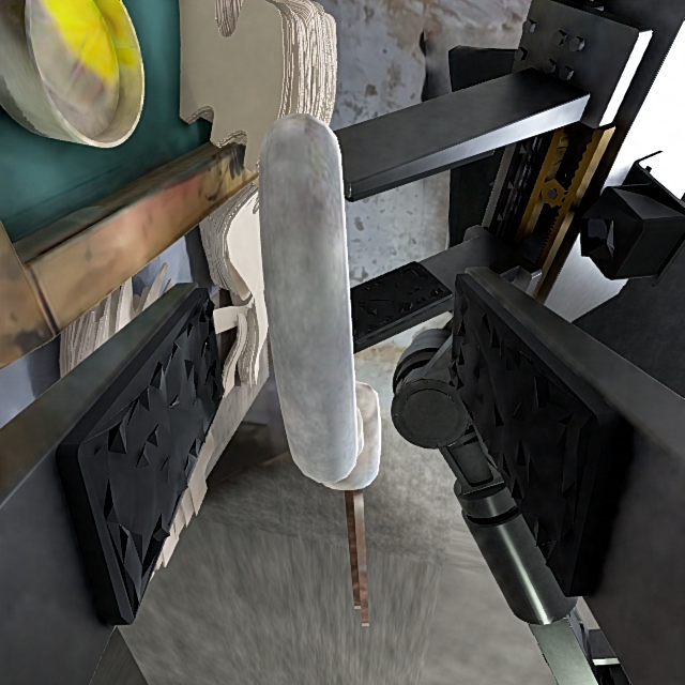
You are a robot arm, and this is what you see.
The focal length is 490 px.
[request] Distance and direction, both horizontal and vertical, from the gripper's aim to point (8, 133) (centimeters)? Number only. Count right and up as positive.
[reply] (-13.7, +3.7)
[request] How far should you strafe to line up with point (218, 323) (centimeters)? Number only. Use signs: + is right.
[reply] -11.0
[request] What's the spacing between the jaw tips and point (202, 267) (centimeters)? Number only.
[reply] 39.4
[request] Would moving the gripper 6 centimeters in its pointing direction leave it still before point (8, 133)?
[reply] Yes.
[request] how far forward must the claw go to be level with point (218, 323)
Measure in centimeters. Number only.
[reply] 37.6
